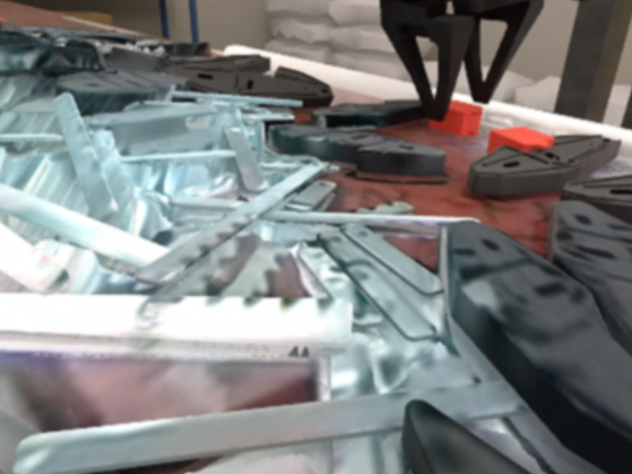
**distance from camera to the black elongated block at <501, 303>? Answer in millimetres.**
Roughly 140 mm from the viewpoint.

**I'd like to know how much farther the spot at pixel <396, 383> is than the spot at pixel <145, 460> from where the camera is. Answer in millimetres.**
Depth difference is 30 mm.

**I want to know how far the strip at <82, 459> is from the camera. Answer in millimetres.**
Its depth is about 100 mm.

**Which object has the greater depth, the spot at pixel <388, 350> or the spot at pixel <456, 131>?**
The spot at pixel <456, 131> lies farther out.

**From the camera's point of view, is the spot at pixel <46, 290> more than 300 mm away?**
No.

